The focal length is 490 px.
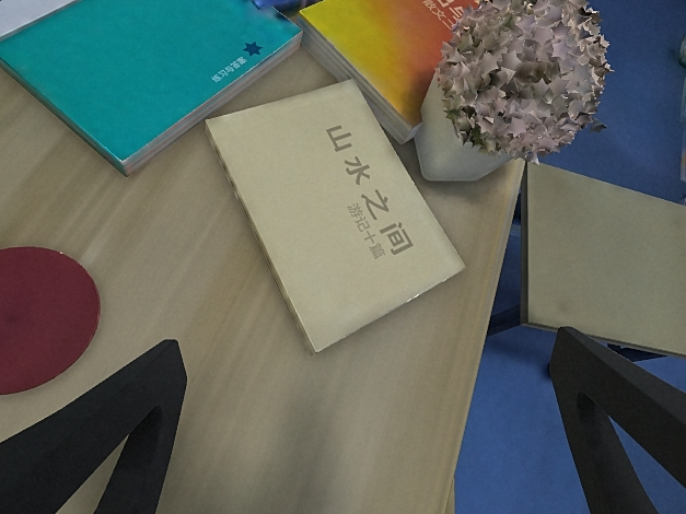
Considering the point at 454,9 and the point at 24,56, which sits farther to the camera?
the point at 454,9

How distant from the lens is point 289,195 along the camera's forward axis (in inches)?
14.48

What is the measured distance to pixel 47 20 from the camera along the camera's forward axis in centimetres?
36.2

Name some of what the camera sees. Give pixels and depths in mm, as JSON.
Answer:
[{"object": "pale yellow paperback book", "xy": [348, 214], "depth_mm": 375}, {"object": "potted pink flower plant", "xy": [497, 102], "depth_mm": 303}]

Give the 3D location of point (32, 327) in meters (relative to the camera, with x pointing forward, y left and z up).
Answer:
(0.309, 0.187, -0.041)

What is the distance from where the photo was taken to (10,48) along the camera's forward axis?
347mm

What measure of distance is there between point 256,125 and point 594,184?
721mm

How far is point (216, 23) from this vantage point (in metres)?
0.40

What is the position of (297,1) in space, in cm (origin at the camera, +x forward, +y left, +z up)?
(42.9, 4.1, 23.2)

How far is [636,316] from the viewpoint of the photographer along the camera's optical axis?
30.96 inches

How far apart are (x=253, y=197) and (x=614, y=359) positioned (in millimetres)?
299

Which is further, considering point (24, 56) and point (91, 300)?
point (24, 56)

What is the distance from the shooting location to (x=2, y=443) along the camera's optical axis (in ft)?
0.25

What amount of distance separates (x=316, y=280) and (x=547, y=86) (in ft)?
0.65

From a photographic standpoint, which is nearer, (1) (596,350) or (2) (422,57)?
(1) (596,350)

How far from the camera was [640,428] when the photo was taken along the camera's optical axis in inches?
3.19

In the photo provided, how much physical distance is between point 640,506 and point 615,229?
869 mm

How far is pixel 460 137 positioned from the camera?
0.34 meters
